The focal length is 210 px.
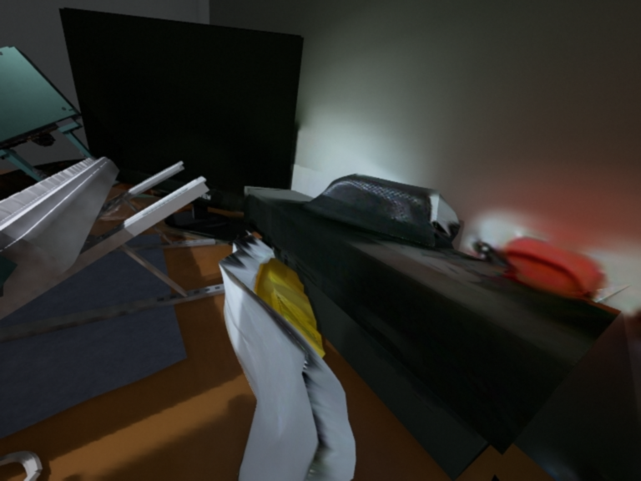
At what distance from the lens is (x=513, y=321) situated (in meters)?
0.095

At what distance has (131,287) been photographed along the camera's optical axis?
0.268 metres

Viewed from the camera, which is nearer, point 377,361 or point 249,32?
point 377,361

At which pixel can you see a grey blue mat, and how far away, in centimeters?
(33, 366), 16.7 centimeters

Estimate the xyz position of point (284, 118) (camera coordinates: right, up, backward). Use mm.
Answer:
(-69, 230, -398)

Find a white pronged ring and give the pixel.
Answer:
[36,468]

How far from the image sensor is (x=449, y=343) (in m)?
0.107

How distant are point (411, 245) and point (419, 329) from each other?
0.079 metres

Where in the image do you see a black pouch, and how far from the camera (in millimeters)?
(426, 223), 172 millimeters

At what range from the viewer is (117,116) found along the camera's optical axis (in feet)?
1.480

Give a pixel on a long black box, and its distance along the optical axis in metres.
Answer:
(434, 322), 0.112 metres

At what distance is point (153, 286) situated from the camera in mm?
277

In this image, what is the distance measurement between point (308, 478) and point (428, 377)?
0.248ft

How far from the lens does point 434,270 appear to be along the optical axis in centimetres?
13.7

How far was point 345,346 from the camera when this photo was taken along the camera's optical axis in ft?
0.719

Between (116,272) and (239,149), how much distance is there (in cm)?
29.3

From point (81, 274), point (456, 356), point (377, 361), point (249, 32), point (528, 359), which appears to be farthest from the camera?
point (249, 32)

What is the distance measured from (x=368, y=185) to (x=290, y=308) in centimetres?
14.8

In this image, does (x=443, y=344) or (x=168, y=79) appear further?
(x=168, y=79)

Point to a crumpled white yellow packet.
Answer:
(295, 436)

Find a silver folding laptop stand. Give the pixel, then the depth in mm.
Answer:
(125, 231), 198 mm

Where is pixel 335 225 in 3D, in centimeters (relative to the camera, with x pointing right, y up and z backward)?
(1.5, 1.5, -20.0)

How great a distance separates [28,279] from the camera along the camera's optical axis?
3.91 inches
